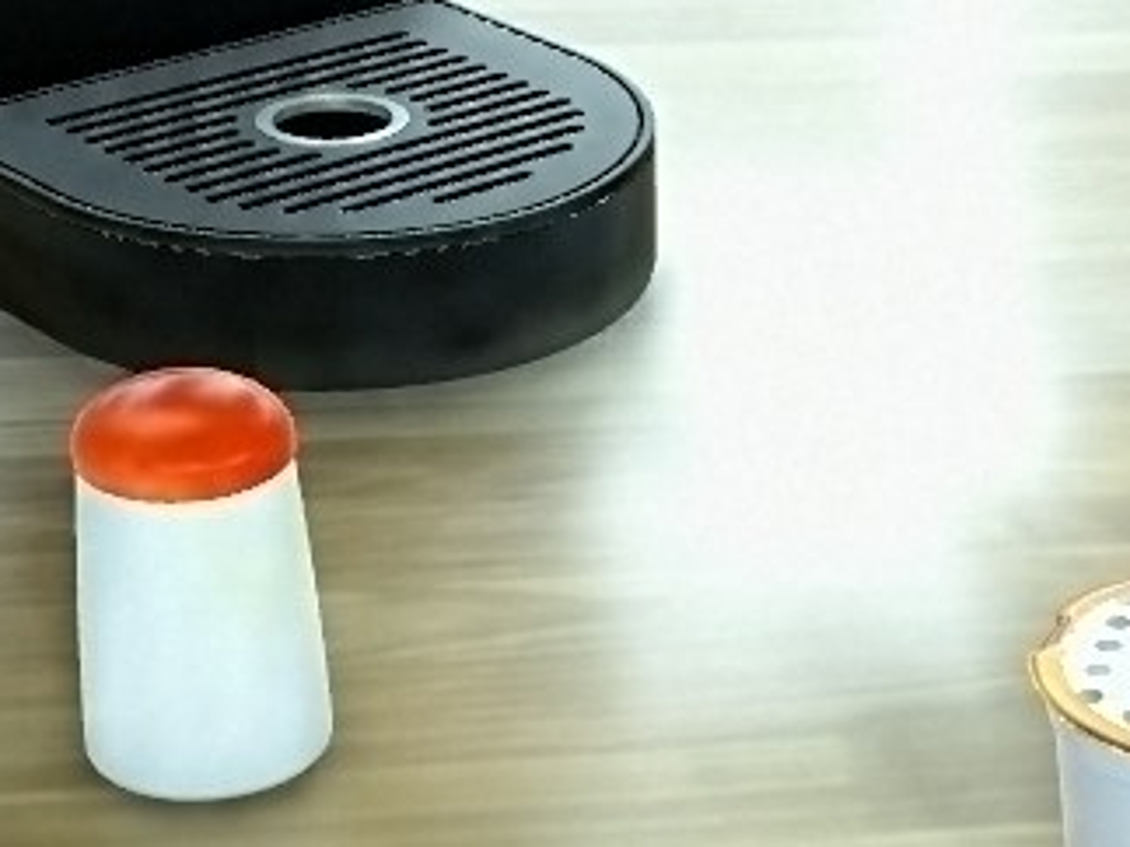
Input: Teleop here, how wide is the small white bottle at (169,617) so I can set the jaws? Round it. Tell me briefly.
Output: 3 cm wide.
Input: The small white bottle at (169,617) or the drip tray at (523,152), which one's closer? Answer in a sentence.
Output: The small white bottle sits closer.
